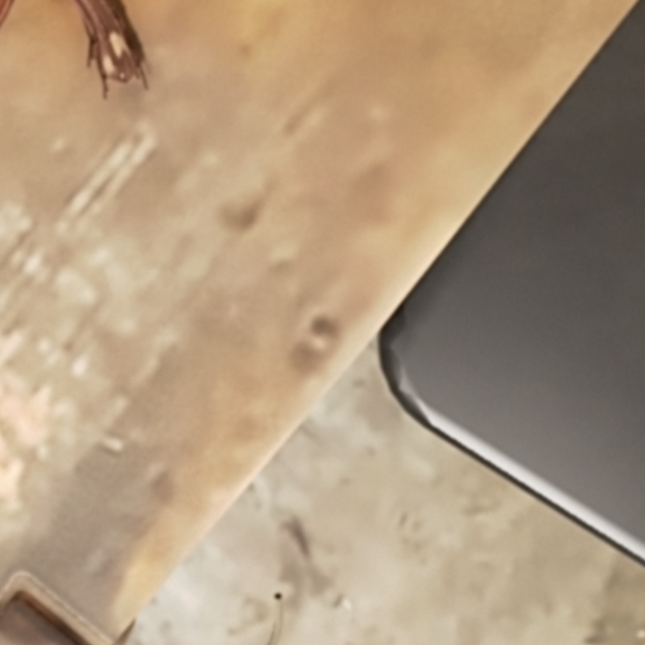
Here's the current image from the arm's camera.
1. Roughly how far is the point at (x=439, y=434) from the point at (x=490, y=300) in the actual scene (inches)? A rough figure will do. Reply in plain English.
Estimated: 4 inches.
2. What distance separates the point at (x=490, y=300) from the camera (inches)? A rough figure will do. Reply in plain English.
35 inches from the camera.
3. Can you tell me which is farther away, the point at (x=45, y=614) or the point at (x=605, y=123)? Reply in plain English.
It would be the point at (x=605, y=123).
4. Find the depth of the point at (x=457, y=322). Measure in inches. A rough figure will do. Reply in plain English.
That's 35 inches.
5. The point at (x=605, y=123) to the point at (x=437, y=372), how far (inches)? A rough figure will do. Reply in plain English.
Around 8 inches.
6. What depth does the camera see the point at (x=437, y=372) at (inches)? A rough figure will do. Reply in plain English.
The point at (x=437, y=372) sits about 36 inches away.
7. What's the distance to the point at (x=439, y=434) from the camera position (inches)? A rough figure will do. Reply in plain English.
The depth is 36 inches.
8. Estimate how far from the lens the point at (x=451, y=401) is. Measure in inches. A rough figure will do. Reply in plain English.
It's 36 inches away.
